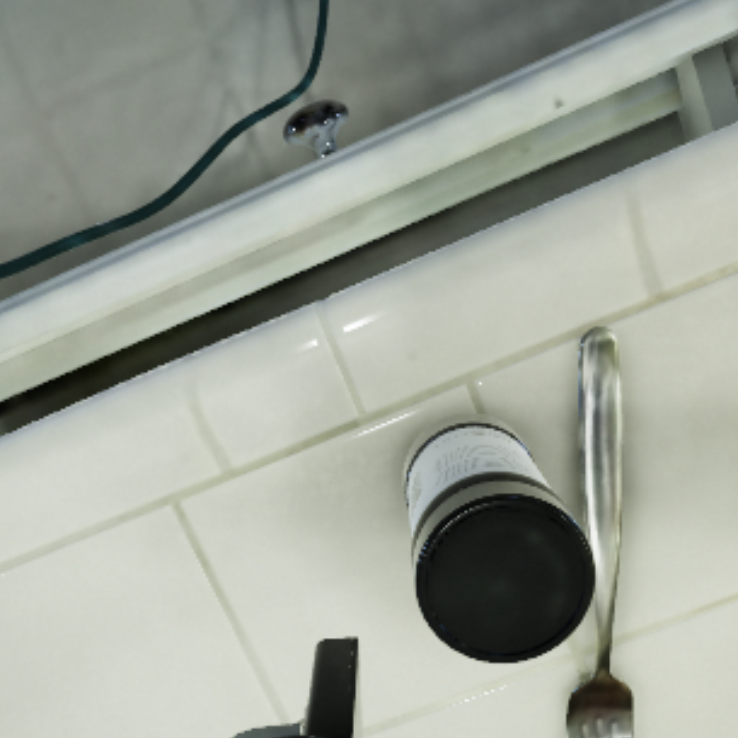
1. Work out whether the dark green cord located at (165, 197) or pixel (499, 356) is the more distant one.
The dark green cord located at (165, 197)
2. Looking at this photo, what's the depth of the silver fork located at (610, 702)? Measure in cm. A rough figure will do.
About 33 centimeters
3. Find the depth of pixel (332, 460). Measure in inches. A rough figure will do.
About 13 inches
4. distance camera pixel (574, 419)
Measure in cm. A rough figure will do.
About 32 centimeters
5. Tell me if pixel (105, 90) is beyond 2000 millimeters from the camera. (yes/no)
No
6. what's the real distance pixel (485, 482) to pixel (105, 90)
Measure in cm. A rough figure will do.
About 110 centimeters
